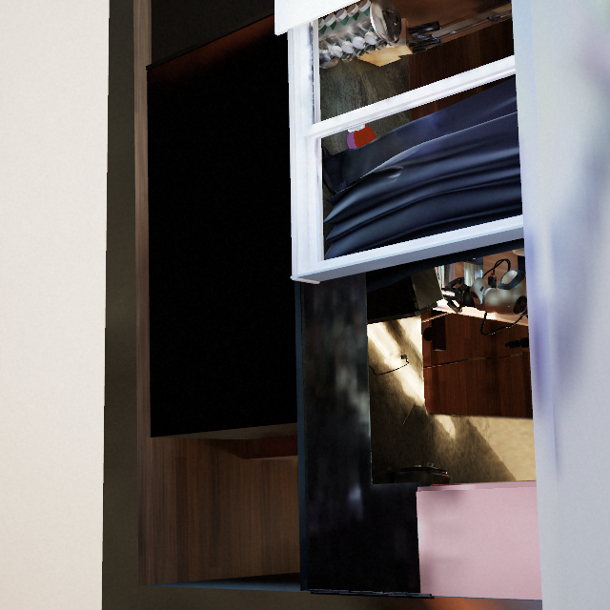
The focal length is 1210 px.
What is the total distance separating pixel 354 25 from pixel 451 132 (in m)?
0.616

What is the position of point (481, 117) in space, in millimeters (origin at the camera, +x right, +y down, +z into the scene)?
(565, -598, 3853)

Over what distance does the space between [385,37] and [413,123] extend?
0.381 m

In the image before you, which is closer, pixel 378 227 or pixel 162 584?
pixel 378 227

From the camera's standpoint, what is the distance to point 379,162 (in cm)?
421.6

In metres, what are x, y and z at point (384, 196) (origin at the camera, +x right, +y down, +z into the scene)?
(0.271, -0.369, 4.112)

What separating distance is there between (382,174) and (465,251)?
508 millimetres

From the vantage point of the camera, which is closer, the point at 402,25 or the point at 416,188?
the point at 416,188

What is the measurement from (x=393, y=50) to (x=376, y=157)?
21.28 inches

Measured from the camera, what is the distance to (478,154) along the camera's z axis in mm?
3854

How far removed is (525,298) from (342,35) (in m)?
1.143

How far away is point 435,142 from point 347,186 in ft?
1.376

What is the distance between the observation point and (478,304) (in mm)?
4308

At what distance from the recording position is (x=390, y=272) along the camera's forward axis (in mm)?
4061

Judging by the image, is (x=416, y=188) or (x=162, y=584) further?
(x=162, y=584)

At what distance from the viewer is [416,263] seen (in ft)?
13.056

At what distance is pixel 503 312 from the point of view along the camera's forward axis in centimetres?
424.9

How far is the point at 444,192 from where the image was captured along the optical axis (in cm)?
392.0

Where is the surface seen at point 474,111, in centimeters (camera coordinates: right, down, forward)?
(54.4, -62.1, 388.2)

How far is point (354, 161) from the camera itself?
435.2 cm

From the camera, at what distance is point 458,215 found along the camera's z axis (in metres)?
3.830
